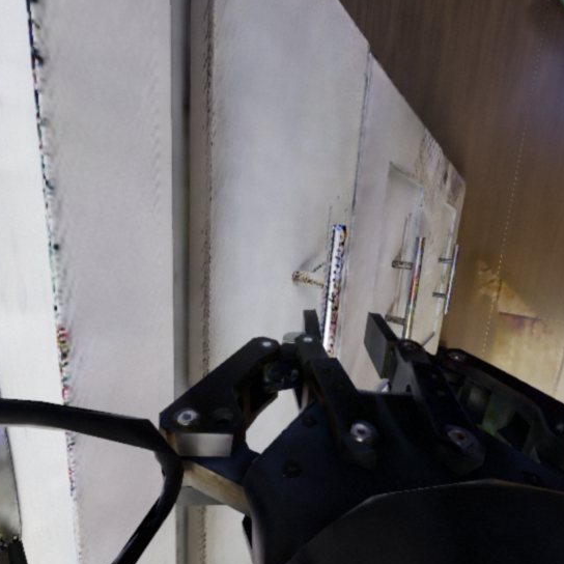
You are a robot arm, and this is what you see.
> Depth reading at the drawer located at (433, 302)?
0.63 meters
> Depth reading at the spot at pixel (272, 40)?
0.15 meters
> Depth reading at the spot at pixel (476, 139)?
0.74 meters
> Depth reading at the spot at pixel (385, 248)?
0.34 meters
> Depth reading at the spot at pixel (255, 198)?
0.16 meters
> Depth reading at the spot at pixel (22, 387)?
0.15 meters
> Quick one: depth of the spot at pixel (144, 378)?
0.11 meters
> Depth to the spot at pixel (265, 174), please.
0.16 meters
